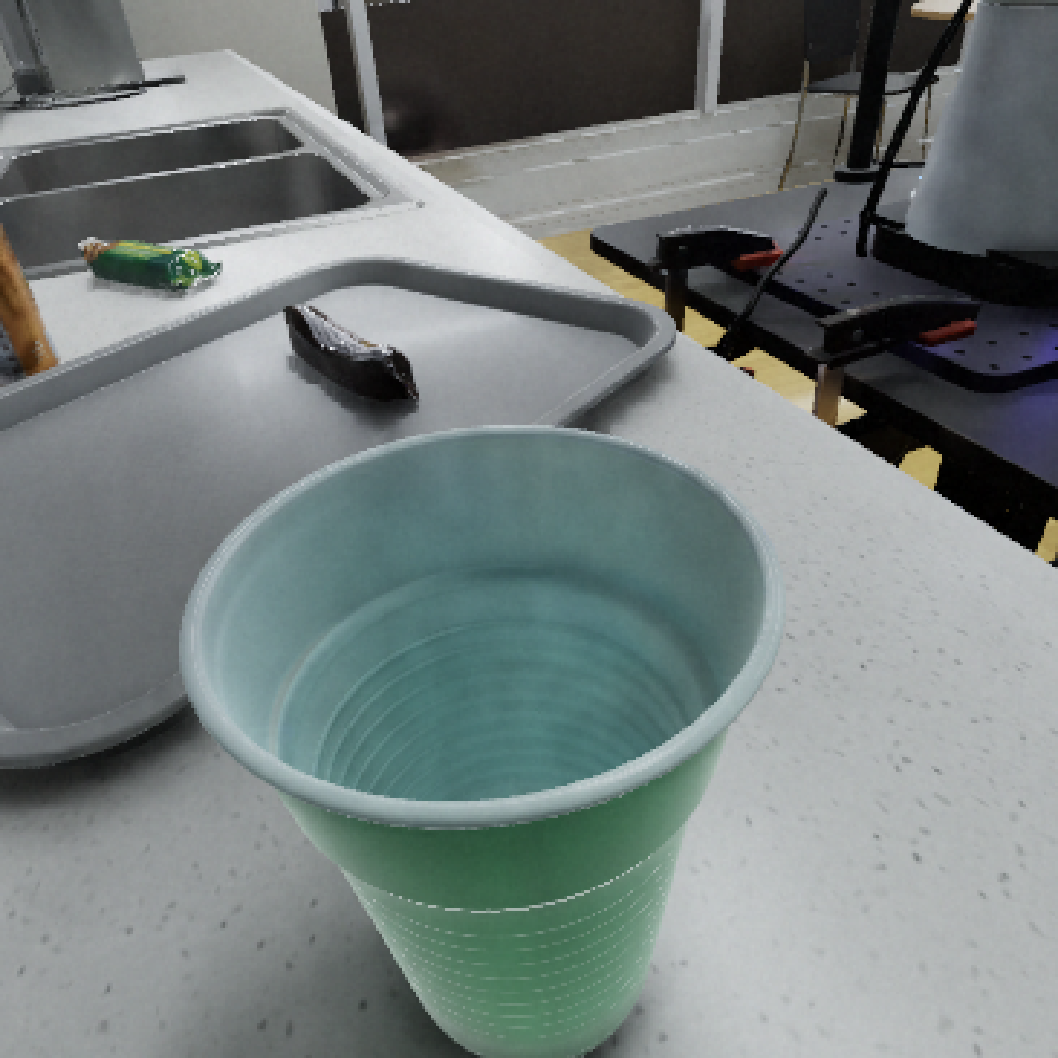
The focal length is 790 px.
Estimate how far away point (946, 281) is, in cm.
56.5
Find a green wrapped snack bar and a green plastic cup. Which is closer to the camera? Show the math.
Green wrapped snack bar: at (151, 261), depth ≈ 62.1 cm
Green plastic cup: at (507, 643), depth ≈ 18.4 cm
Compare the depths: 18.4 < 62.1
Closer: green plastic cup
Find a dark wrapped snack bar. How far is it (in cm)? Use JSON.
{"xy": [371, 368], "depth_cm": 41.6}
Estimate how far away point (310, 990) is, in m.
0.192
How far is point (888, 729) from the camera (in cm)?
23.9
